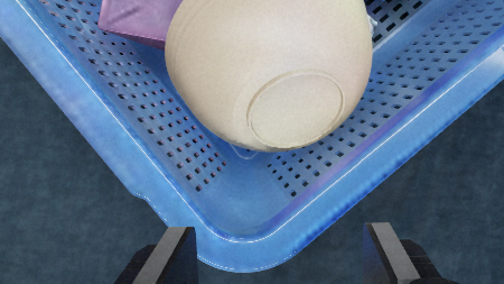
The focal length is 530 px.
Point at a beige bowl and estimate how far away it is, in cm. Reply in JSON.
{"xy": [304, 46], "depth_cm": 24.7}
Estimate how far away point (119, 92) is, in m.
0.259
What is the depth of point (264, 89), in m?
0.249
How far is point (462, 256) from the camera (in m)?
0.364
